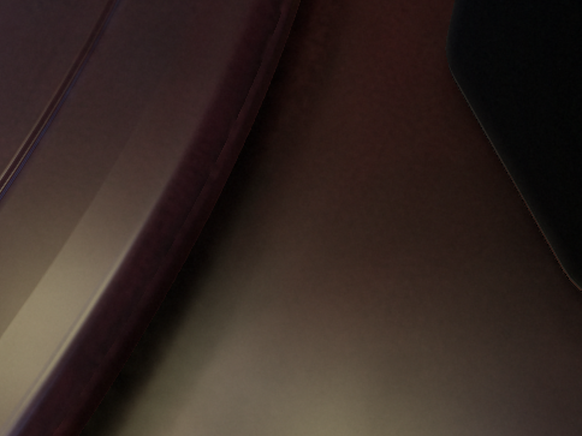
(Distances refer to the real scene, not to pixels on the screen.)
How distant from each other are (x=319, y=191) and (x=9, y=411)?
120 mm

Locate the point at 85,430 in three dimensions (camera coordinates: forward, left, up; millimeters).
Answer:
(263, 59, -61)

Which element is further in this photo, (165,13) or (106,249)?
(165,13)

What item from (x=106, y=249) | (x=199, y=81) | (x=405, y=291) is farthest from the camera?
(x=405, y=291)

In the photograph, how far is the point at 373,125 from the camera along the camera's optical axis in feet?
0.996

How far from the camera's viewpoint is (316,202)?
0.958ft

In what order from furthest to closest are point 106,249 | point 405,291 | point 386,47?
point 386,47 → point 405,291 → point 106,249

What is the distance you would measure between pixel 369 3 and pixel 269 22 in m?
0.068

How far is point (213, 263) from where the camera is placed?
0.284 m

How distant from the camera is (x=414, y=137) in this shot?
0.988ft

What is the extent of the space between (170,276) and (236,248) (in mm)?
44

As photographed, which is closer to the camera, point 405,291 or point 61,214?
point 61,214

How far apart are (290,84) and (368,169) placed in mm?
42

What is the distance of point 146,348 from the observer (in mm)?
273

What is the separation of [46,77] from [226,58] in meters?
0.051

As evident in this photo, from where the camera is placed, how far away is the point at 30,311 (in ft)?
0.750

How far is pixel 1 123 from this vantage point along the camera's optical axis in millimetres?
251

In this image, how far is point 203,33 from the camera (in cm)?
26.3

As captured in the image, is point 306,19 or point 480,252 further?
point 306,19

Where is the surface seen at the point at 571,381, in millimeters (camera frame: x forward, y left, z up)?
(265, -83, -48)

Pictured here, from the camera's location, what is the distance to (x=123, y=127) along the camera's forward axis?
9.85 inches

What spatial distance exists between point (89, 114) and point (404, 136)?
0.106 meters

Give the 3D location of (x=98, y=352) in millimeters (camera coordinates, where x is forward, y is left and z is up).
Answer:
(228, 48, -34)
